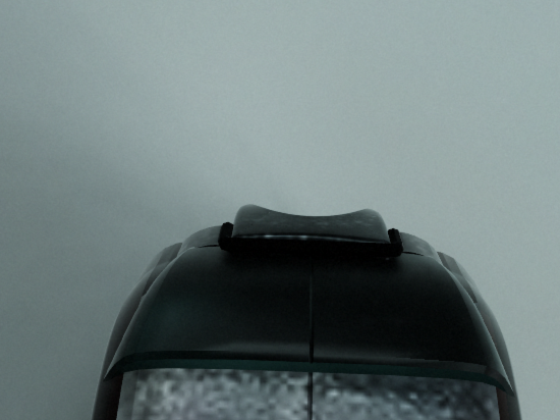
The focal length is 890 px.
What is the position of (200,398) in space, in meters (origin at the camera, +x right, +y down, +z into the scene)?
(-0.007, 0.017, 0.080)

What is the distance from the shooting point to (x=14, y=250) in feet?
0.590

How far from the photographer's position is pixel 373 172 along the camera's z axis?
0.624 feet

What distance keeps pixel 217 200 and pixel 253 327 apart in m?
0.105

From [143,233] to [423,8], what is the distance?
0.088 m

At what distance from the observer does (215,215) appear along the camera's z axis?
184 millimetres

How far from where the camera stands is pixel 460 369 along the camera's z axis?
81 millimetres

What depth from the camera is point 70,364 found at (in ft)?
0.550

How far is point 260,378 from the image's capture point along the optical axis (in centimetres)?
8.1

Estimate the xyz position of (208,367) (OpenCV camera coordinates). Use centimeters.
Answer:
(-0.7, 1.4, 8.2)

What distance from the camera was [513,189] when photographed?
0.189m

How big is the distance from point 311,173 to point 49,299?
0.059m

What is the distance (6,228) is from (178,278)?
0.104 m

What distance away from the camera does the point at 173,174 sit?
189 millimetres

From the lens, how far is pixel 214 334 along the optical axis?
0.271 ft

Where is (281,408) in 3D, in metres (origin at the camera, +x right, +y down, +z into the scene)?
(0.000, 0.018, 0.079)
